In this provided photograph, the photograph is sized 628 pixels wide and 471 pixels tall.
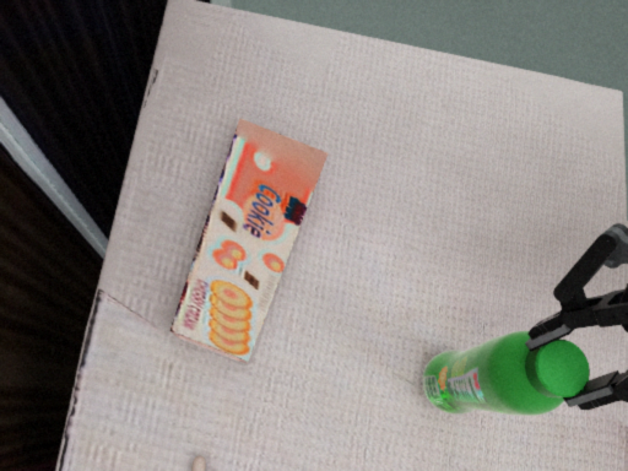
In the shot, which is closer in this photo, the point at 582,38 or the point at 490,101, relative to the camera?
the point at 490,101

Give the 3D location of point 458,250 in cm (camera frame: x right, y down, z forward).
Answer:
(17.3, 1.8, 70.6)

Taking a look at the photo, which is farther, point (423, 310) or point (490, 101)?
point (490, 101)

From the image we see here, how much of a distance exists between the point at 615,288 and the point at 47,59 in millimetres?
717

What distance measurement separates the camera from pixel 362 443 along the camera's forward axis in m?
0.63

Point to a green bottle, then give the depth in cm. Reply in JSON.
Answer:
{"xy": [483, 382], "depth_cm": 46.9}

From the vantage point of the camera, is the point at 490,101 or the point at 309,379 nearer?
the point at 309,379

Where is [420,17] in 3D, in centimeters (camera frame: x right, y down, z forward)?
(29.2, -59.9, 161.6)

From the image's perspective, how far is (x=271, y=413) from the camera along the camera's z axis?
62.1 cm

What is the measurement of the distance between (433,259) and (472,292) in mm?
60

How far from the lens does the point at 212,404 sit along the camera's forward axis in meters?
0.62

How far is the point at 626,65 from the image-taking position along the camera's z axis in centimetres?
167.4

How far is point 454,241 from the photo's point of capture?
709 mm

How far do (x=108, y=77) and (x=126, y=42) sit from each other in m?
0.06

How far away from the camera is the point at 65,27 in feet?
2.13

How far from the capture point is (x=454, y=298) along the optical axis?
2.257ft

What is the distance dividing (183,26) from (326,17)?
914 millimetres

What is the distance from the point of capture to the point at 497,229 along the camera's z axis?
0.72 meters
